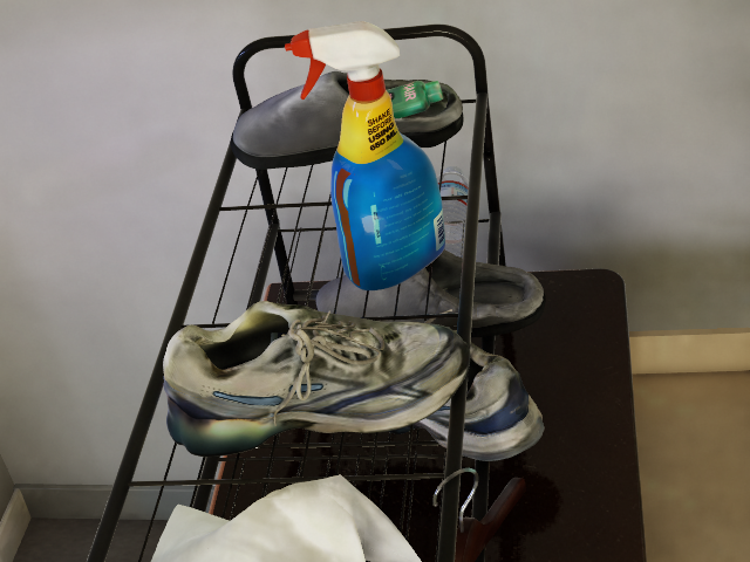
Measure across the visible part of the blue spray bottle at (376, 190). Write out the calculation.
Physical size ≈ 10.2 cm
Endpoints: (331, 198), (436, 180)
Size in the image = sqrt((436 - 331)^2 + (198 - 180)^2) = 107 px
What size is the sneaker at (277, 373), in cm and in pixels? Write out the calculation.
Physical size ≈ 26.5 cm
Endpoints: (164, 390), (467, 345)
Size in the image = sqrt((467 - 164)^2 + (390 - 345)^2) = 306 px
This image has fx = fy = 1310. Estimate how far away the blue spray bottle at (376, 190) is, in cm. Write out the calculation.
Depth = focal length * physical size / size in the image = 1310 * 10.2 / 107 = 124.9 cm
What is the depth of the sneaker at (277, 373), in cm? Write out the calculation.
Depth = focal length * physical size / size in the image = 1310 * 26.5 / 306 = 113.4 cm
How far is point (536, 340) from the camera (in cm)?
166.0
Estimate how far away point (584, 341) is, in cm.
164.6
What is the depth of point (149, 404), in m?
1.20
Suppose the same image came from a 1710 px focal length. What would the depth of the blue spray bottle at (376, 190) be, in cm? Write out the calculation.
Depth = focal length * physical size / size in the image = 1710 * 10.2 / 107 = 163.0 cm
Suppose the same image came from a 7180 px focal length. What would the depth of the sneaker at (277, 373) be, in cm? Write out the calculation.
Depth = focal length * physical size / size in the image = 7180 * 26.5 / 306 = 621.8 cm
